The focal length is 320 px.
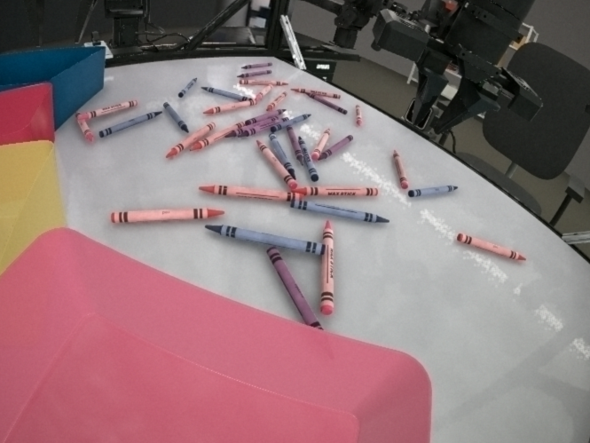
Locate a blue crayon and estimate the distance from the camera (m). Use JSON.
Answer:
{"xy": [272, 138], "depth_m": 0.365}

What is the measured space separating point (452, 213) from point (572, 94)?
124.3 cm

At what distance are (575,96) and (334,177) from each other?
4.388 feet

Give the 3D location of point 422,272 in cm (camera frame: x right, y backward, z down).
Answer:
(10.7, -25.2, 4.4)

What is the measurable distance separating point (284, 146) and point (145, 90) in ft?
0.857

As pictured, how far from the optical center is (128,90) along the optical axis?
0.430 metres

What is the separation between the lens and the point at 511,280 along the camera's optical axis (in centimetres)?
26.4

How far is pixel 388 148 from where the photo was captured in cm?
42.8

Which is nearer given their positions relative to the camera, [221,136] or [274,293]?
[274,293]

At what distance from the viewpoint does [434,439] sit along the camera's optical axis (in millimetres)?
145

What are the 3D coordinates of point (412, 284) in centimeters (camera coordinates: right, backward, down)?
(9.2, -24.0, 5.0)

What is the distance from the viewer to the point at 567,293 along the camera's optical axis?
26.3 cm

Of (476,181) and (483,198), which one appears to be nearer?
(483,198)

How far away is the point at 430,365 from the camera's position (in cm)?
18.5

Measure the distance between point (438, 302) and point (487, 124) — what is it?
4.463 ft

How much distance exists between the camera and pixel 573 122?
36.72 inches

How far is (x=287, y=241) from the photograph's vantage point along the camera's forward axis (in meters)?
0.235

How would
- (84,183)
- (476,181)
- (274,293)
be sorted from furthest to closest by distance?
(476,181)
(84,183)
(274,293)
